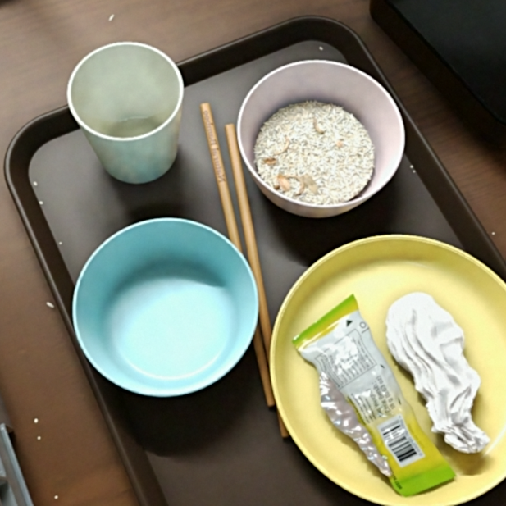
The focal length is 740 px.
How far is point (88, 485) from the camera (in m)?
0.485
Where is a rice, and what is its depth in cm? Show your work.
Location: (324, 168)
Edges: (260, 132), (371, 172)
Apparent size = √((371 − 260)² + (172 − 132)²) = 118 px
Physical size ≈ 8.8 cm
Depth = focal length × physical size ÷ apparent size = 740 × 8.8 ÷ 118 = 55.2 cm
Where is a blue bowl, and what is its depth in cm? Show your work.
Location: (148, 293)
Edges: (72, 307), (258, 307)
Apparent size = 258 − 72 = 186 px
Physical size ≈ 11.9 cm
Depth = focal length × physical size ÷ apparent size = 740 × 11.9 ÷ 186 = 47.3 cm
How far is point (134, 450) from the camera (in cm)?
48.2
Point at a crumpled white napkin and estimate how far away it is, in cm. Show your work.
Location: (422, 336)
Edges: (403, 296), (483, 449)
Apparent size = √((483 − 403)² + (449 − 296)²) = 173 px
Physical size ≈ 11.0 cm
Depth = focal length × physical size ÷ apparent size = 740 × 11.0 ÷ 173 = 47.1 cm
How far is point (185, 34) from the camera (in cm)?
61.6
